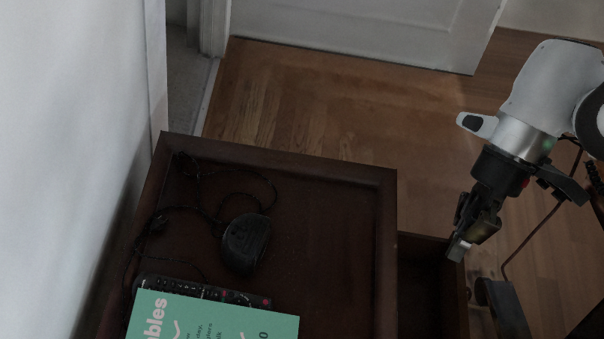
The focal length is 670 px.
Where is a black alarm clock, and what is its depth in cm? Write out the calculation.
Position in the image: (239, 253)
Edge pixels: (233, 270), (255, 214)
Apparent size = √((255 - 233)² + (270 - 214)²) = 60 px
Physical size ≈ 9.6 cm
Distance from the camera = focal length × physical size / apparent size = 670 × 9.6 / 60 = 107.2 cm
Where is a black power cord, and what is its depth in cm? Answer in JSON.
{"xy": [158, 226], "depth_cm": 108.6}
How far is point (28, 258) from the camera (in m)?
0.735
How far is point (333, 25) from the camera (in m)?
2.289
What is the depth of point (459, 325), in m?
1.048
